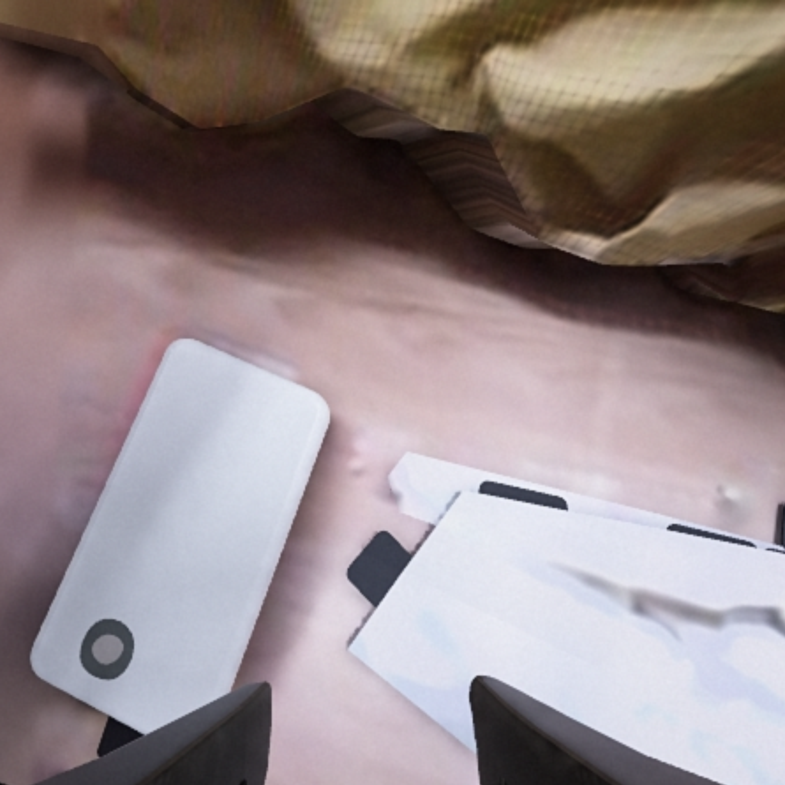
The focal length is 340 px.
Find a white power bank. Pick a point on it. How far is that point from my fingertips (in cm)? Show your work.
Where the fingertips would meet: at (371, 710), depth: about 6.6 cm
White power bank: at (184, 609), depth: about 13.7 cm
Ahead = object depth - fingertip depth = 13.7 - 6.6 = 7.1 cm
Right of the fingertips: about -7.4 cm
Down from the fingertips: about 1.9 cm
Straight-line distance = sqrt(ahead^2 + right^2 + down^2) = sqrt(7.1^2 + (-7.4)^2 + 1.9^2) = 10.4 cm
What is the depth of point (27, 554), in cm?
15.8
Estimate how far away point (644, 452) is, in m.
0.160
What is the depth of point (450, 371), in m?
0.167
